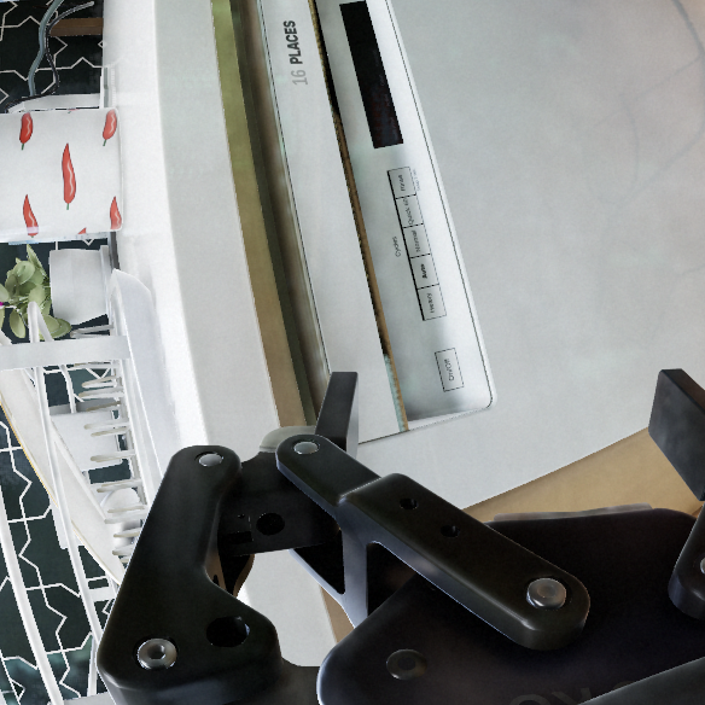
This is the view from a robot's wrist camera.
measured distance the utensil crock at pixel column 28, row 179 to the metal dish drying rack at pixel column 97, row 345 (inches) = 9
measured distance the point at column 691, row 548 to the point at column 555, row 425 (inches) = 12
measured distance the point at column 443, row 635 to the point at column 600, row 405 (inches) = 14
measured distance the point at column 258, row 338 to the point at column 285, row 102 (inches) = 6
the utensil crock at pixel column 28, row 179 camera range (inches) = 19
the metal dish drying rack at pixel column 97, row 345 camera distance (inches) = 14
